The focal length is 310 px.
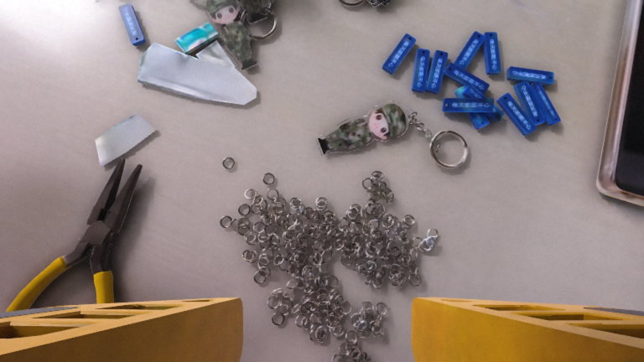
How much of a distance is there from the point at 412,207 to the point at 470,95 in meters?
0.080

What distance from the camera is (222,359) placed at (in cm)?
6.7

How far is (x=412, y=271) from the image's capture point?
0.620 ft

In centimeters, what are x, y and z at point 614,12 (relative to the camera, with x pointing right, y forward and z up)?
(20.5, 22.1, 11.9)

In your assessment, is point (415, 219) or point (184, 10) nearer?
point (415, 219)

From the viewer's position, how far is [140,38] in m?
0.207

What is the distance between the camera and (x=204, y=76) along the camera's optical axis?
0.673ft

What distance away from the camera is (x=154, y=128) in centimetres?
19.9

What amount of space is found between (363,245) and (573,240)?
0.427 ft

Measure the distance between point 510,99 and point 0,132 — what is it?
326 millimetres

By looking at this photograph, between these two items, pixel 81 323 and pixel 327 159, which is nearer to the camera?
pixel 81 323

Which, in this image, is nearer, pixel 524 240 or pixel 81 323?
pixel 81 323

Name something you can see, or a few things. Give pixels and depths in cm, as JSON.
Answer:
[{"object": "blue tag", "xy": [516, 118], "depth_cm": 20.3}, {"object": "yellow handled needle nose pliers", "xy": [97, 220], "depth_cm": 18.2}, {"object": "white paper scrap", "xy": [107, 148], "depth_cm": 19.6}, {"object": "green camouflage keychain", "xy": [380, 124], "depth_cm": 19.9}]

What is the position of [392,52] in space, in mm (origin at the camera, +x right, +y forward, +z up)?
(47, 213, 87)

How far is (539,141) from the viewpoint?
0.670ft

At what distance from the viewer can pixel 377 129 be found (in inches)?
7.83

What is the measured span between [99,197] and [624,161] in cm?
31.3

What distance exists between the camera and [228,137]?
201 millimetres
